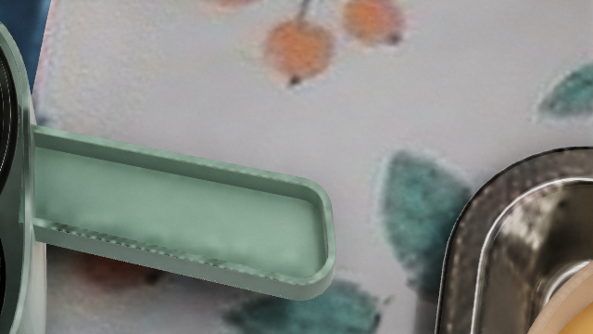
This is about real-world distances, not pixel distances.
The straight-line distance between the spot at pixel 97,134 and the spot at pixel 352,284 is 3 inches.
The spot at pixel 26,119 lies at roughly 22 inches from the camera.
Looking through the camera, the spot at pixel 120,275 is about 23 inches away.
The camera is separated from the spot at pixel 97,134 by 24 inches.
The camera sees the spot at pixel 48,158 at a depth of 22 inches.
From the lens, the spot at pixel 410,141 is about 24 inches away.
